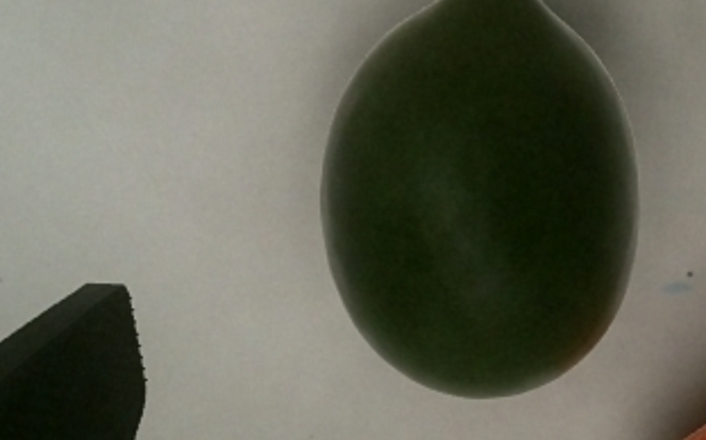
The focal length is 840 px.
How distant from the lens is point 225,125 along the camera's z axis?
18.5 cm

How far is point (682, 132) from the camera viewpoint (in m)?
0.174

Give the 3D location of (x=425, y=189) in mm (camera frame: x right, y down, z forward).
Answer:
(11, -5, 123)

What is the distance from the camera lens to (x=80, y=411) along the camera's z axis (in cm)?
11.1

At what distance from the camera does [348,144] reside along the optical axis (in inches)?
5.25

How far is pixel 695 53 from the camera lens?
166 mm

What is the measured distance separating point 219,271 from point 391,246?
0.085m

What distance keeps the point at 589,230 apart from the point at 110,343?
0.228 ft

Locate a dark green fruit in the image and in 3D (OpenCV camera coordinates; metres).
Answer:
(468, 121), at (0.017, -0.014, 0.120)

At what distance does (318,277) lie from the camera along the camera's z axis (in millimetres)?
202

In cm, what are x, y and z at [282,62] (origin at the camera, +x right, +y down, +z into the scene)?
(-1.5, -3.3, 17.7)

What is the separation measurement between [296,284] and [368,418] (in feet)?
0.142

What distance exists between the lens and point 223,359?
0.709 ft

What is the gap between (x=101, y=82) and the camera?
0.184 metres
